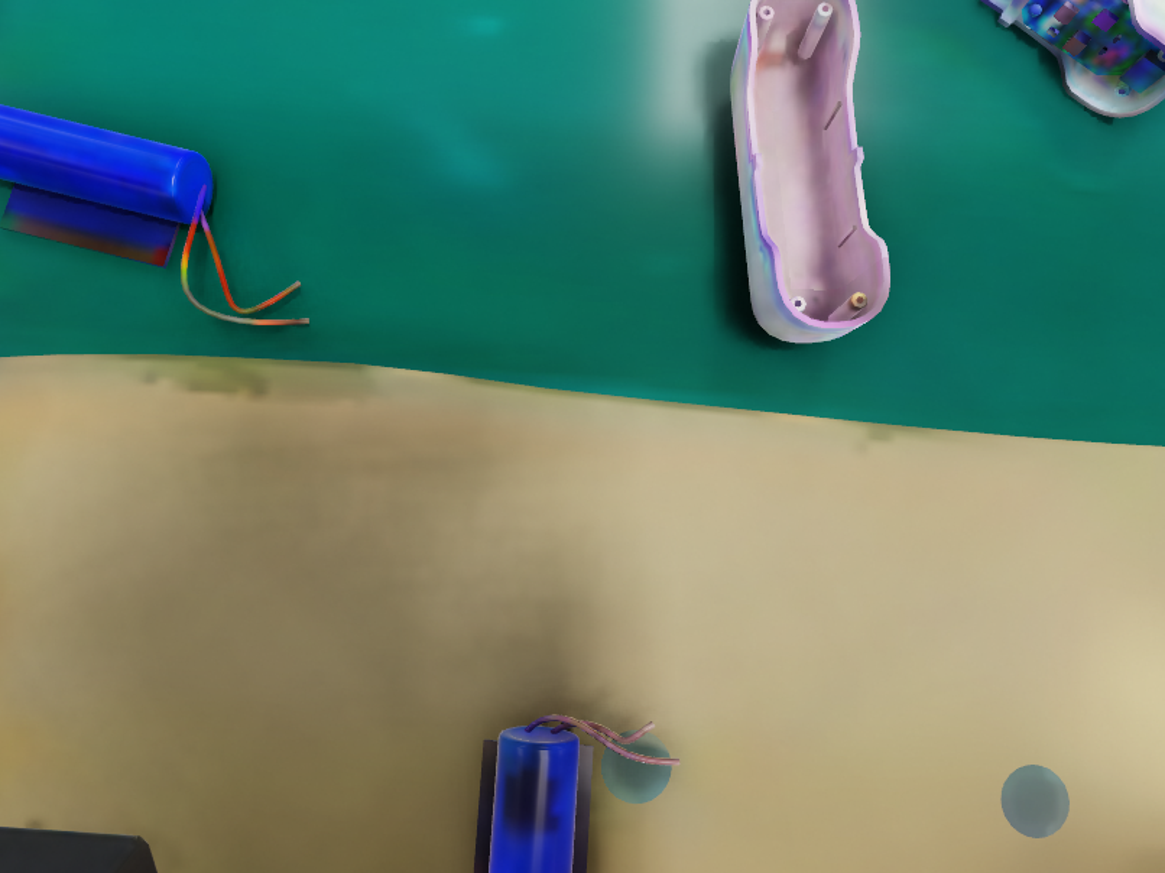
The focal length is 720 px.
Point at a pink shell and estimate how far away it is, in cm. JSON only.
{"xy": [787, 87], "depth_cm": 20.6}
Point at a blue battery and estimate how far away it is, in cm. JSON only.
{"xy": [555, 775], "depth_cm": 15.6}
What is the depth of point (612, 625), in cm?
17.8
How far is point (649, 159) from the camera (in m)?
0.207
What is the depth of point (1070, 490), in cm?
18.7
